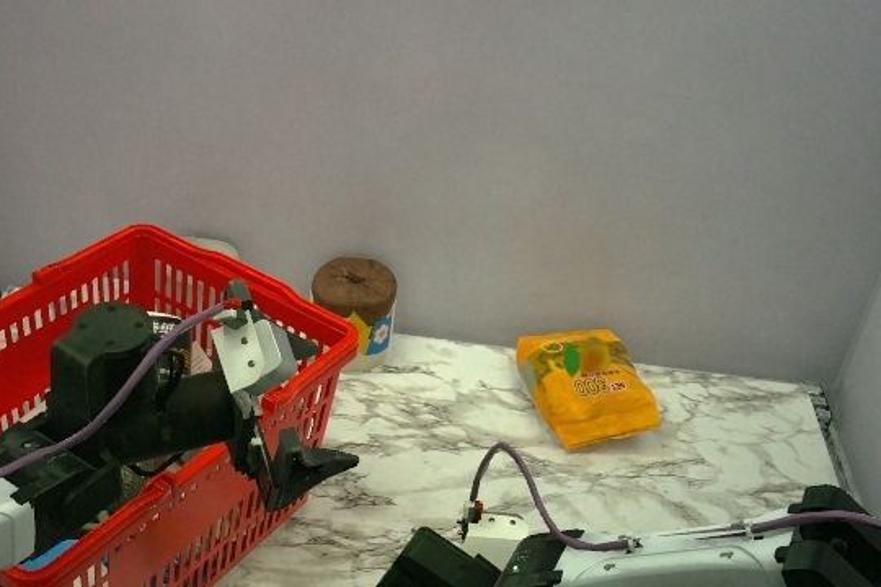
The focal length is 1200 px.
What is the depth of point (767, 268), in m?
1.599
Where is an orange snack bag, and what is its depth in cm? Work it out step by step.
Pixel: (588, 377)
Endpoints: (530, 396), (636, 373)
Apparent size = sqrt((636 - 530)**2 + (396 - 373)**2) = 108 px
True size ~ 13.9 cm
Distance = focal length * true size / apparent size = 1200 * 13.9 / 108 = 154.4 cm
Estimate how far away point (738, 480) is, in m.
1.497
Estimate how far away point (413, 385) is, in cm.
156.8
